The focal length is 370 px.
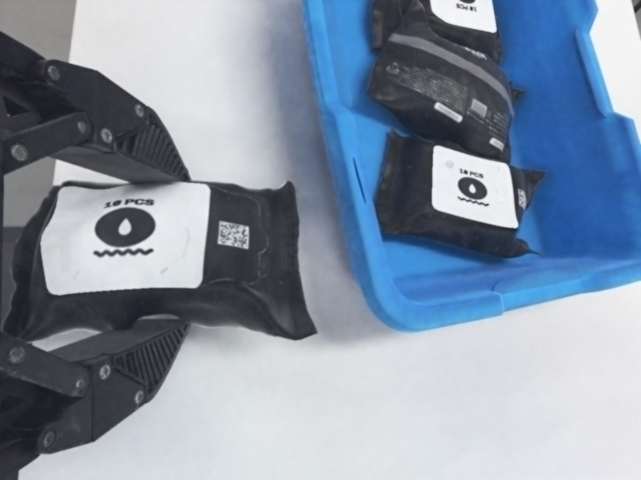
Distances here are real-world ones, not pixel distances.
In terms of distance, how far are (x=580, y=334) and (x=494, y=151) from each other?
0.178 m

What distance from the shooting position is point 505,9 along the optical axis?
33.4 centimetres

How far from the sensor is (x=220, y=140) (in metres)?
0.244

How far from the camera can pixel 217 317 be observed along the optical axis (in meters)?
0.163

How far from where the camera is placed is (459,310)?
0.607 feet

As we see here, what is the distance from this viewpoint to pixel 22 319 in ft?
0.491

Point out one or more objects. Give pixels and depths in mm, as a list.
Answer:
- black packet (62, 254): 149 mm

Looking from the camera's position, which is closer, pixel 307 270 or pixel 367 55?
pixel 307 270

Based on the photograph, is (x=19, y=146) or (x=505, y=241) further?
(x=505, y=241)

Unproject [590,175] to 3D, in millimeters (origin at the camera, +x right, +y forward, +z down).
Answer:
(211, 287, -51)

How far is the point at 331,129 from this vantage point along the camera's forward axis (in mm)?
189

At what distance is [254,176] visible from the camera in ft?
0.812

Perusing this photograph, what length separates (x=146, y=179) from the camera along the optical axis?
16.8 centimetres

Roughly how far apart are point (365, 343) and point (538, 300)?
110mm

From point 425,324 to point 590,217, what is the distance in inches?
8.02

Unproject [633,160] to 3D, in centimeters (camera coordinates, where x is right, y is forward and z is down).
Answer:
(22.5, 26.4, -5.7)

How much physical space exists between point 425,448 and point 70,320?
0.753 feet

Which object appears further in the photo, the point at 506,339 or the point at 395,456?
the point at 506,339
